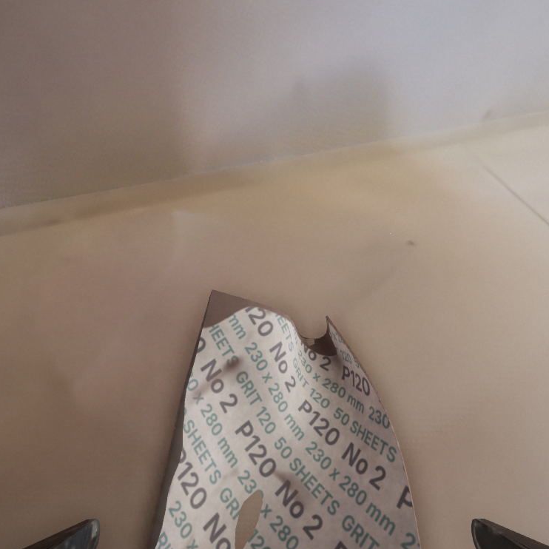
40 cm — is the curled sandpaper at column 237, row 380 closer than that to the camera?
Yes
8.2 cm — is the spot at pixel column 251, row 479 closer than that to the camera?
No
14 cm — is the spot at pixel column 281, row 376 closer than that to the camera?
No
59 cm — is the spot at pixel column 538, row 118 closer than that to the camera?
Yes
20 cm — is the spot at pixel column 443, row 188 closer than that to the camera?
No
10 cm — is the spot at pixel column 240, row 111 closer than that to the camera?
No
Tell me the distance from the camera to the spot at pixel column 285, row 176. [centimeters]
29 cm
